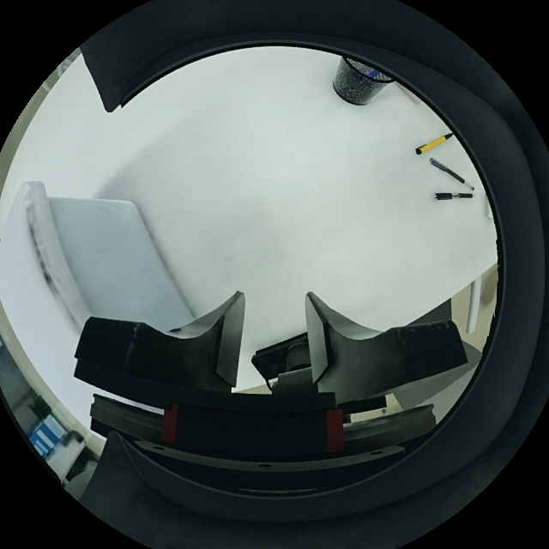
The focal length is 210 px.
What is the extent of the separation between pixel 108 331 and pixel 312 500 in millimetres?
48

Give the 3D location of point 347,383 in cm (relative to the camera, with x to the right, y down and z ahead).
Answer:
(2.6, 3.8, 6.3)

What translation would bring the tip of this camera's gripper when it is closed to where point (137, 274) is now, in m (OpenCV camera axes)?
(-0.208, -0.012, 0.123)

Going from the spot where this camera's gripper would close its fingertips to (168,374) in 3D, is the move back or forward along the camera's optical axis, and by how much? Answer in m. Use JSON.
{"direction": "back", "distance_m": 0.100}

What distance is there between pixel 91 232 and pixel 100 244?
0.072 ft

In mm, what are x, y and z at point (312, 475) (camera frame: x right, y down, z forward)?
(6, 31, 20)

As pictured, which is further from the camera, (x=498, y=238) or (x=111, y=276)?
(x=111, y=276)

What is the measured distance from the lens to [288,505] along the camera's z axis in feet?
0.028

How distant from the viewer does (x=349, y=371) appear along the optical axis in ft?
0.202

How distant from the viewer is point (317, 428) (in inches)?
1.06

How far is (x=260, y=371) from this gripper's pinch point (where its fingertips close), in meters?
0.304

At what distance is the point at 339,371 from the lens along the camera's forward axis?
7.3cm

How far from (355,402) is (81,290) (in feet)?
0.865

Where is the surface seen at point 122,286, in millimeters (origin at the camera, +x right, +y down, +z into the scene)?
(-206, 17, 227)

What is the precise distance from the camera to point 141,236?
0.309 m

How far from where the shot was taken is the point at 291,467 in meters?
0.023

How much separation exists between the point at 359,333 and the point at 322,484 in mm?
58

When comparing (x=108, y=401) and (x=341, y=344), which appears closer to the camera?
(x=108, y=401)

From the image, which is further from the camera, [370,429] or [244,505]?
[370,429]

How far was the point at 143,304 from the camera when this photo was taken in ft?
0.844

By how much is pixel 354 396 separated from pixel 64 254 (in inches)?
11.01

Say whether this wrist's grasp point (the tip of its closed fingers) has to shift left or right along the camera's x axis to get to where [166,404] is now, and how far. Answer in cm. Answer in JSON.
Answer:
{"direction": "left", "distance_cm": 1.8}

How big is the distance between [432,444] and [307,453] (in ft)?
0.078

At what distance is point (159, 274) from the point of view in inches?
12.80

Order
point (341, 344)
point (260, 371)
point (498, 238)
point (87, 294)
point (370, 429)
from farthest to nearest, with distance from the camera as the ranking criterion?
point (260, 371), point (87, 294), point (341, 344), point (370, 429), point (498, 238)

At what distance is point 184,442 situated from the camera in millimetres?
25

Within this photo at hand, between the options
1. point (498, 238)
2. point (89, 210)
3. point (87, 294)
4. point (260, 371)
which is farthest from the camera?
point (260, 371)
